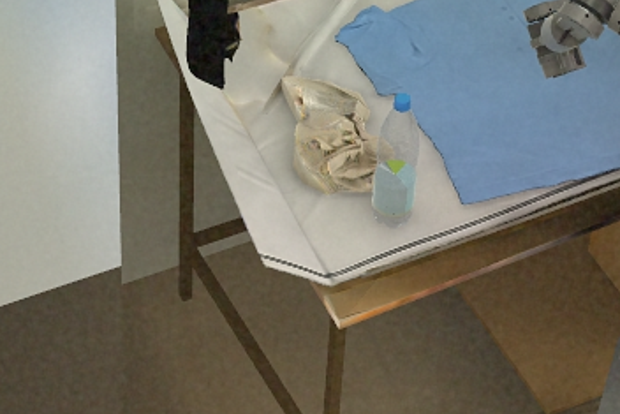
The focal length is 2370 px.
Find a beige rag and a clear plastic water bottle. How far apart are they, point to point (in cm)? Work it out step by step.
Beige rag: at (330, 129), depth ≈ 466.3 cm
Clear plastic water bottle: at (395, 192), depth ≈ 451.5 cm
Difference across the image ≈ 18.5 cm
Depth difference = 466.3 - 451.5 = 14.8 cm
Total distance = √(difference across the image² + depth difference²) = √(18.5² + 14.8²) = 23.7 cm
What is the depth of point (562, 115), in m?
4.860
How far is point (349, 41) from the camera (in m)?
4.947
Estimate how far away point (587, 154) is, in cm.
479.0
